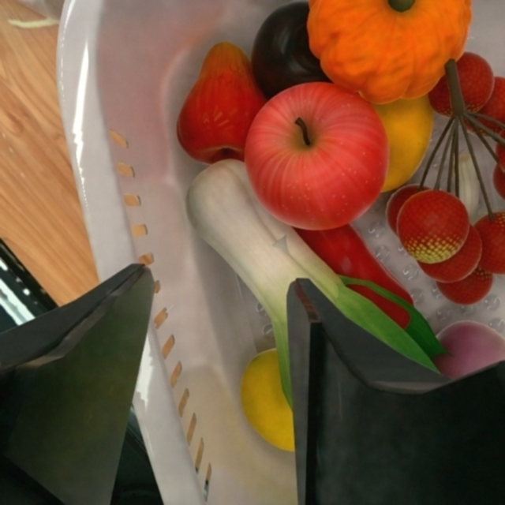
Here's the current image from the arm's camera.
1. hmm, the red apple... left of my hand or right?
Right.
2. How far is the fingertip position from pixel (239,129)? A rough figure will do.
15 cm.
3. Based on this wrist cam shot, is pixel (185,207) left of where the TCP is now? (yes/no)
Yes.
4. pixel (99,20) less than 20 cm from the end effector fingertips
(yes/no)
Yes.
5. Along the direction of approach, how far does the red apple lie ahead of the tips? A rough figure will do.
10 cm.
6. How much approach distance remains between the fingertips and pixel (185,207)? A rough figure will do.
12 cm.
